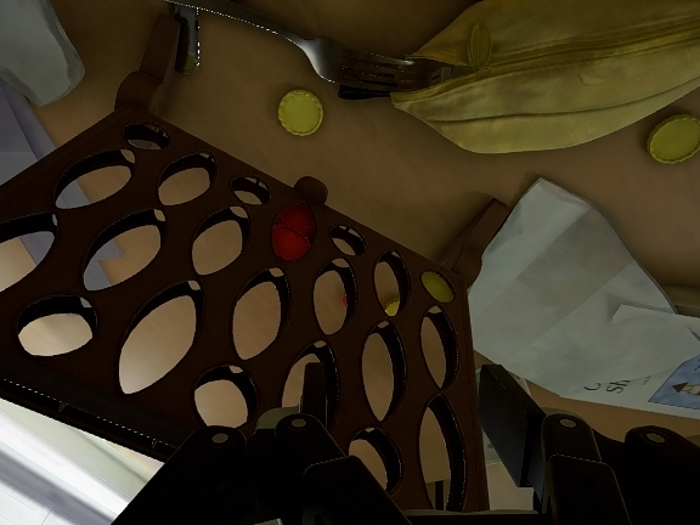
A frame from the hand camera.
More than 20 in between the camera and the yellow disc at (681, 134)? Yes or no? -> No.
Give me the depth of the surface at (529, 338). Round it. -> 16 in.
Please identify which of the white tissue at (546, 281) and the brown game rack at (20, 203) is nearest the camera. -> The brown game rack.
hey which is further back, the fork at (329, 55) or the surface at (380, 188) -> The surface at (380, 188).
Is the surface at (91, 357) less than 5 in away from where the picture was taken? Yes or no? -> No.
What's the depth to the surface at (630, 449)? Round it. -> 4 in.
